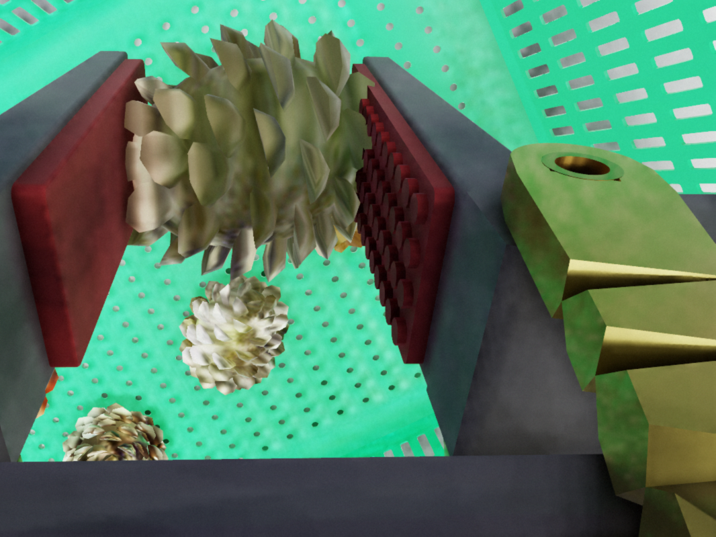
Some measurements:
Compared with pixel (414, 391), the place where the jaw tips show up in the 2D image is higher.
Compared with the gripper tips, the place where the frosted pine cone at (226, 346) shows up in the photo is lower.
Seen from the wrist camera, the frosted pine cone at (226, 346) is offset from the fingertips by 1.1 cm left.
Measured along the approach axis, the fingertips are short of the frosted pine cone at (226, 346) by 5.9 cm.
